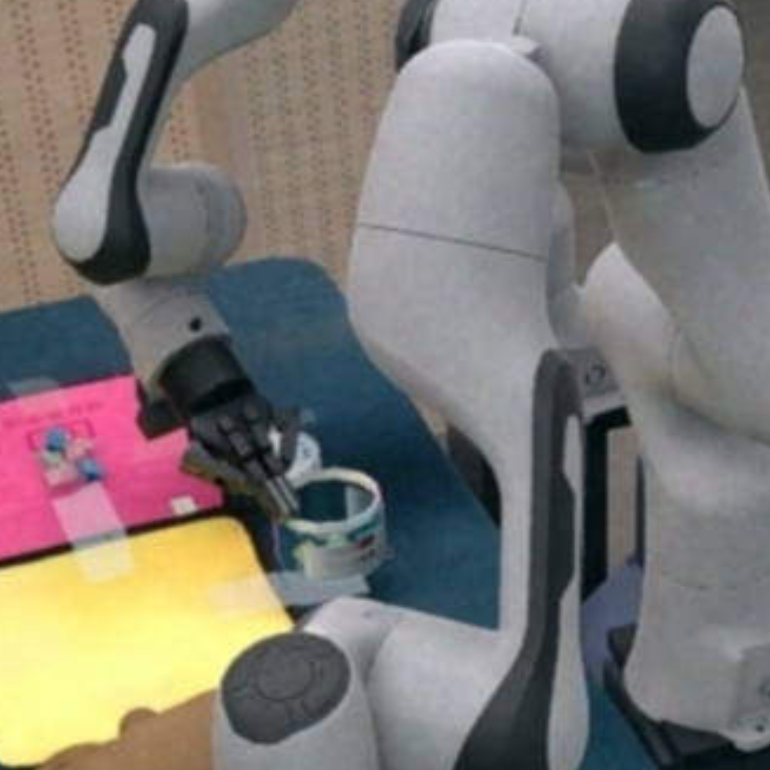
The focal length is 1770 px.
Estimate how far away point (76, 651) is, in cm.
158.9
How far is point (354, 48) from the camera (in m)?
2.569
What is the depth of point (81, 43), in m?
2.415
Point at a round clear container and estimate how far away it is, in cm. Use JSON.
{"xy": [323, 545], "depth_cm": 158.7}
